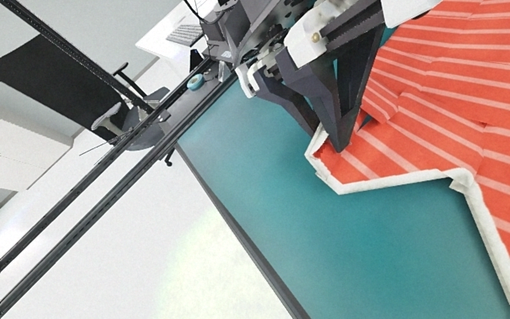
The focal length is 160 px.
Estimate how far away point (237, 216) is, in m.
0.211
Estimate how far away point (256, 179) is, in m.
0.226
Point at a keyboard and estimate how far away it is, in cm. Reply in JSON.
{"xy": [181, 36], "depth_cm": 79.2}
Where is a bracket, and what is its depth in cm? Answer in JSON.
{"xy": [223, 67], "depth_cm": 34.3}
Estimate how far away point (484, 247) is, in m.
0.118
